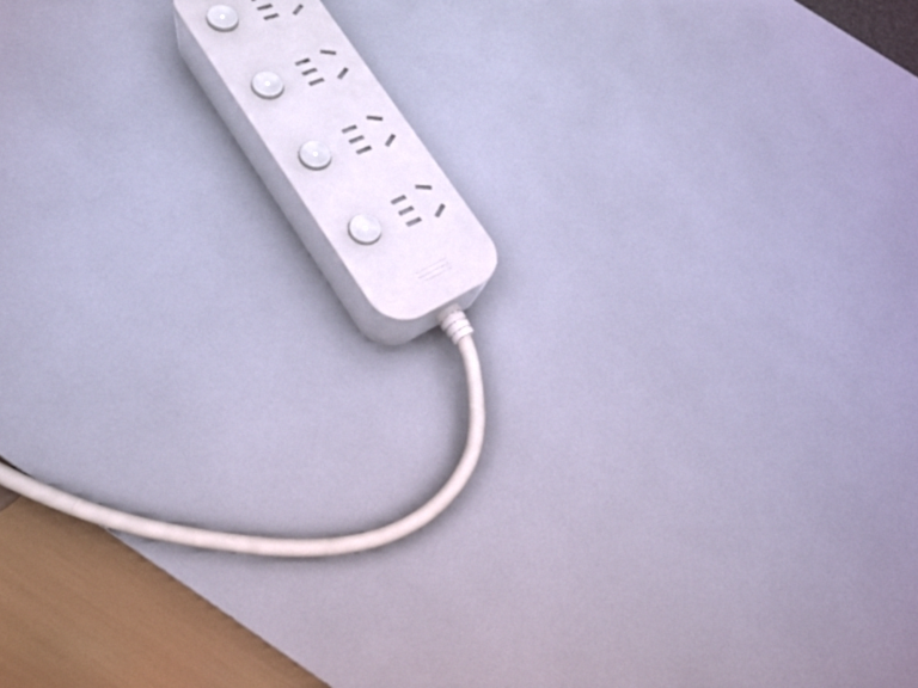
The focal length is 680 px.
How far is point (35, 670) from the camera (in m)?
0.26
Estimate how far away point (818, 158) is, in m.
0.42
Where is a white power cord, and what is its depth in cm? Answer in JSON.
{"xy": [181, 536], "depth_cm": 26.4}
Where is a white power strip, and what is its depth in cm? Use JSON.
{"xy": [371, 165], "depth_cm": 31.1}
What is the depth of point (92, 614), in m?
0.27
